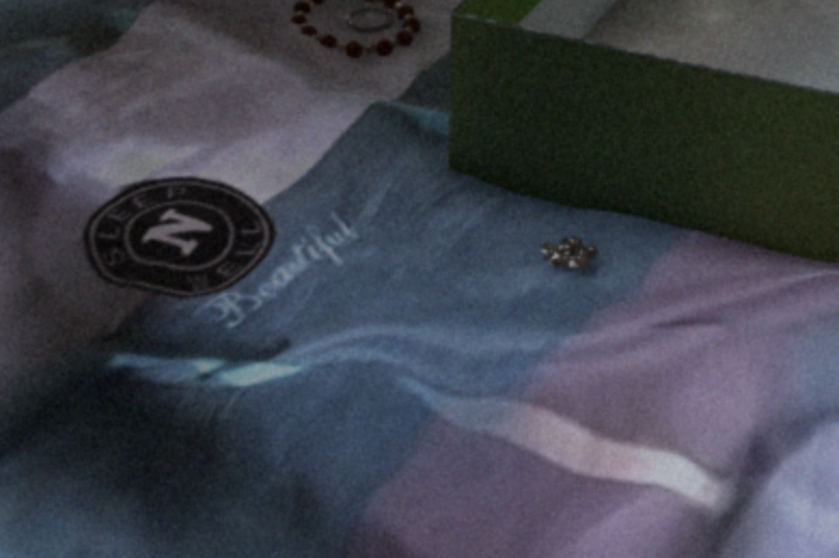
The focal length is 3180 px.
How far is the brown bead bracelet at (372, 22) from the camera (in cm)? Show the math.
True size ≈ 5.6 cm
Edges: (291, 17), (420, 26)
Apparent size = √((420 − 291)² + (26 − 17)²) = 129 px
Depth = focal length × true size / apparent size = 3180 × 5.6 / 129 = 138.0 cm
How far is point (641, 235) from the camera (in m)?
1.218
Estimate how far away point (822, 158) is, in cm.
117.8
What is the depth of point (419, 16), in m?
1.393
